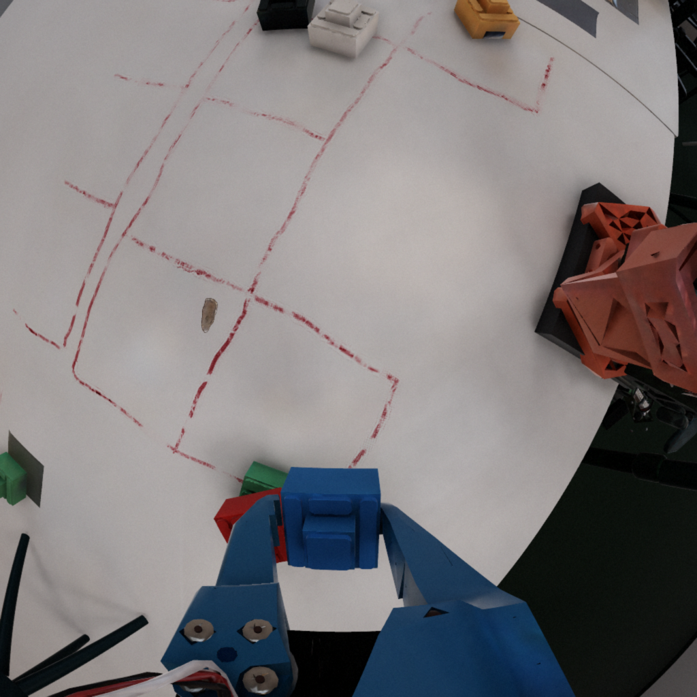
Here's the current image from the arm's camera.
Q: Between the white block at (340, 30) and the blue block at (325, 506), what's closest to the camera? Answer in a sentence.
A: The white block at (340, 30) and the blue block at (325, 506) differ in depth, and the closer of them is the blue block.
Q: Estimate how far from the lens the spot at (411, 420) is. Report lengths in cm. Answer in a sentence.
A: From the lens, the spot at (411, 420) is about 18.9 centimeters away.
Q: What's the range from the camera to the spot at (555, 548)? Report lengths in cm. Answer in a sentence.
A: The distance from the camera to the spot at (555, 548) is 101.8 centimeters.
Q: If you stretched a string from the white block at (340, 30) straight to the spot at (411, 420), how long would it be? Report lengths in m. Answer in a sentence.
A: The segment joining the white block at (340, 30) and the spot at (411, 420) has a length of 0.229 meters.
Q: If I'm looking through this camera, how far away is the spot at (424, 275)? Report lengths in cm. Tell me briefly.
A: The depth of the spot at (424, 275) is 18.0 centimeters.
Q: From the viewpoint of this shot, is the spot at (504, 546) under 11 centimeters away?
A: no
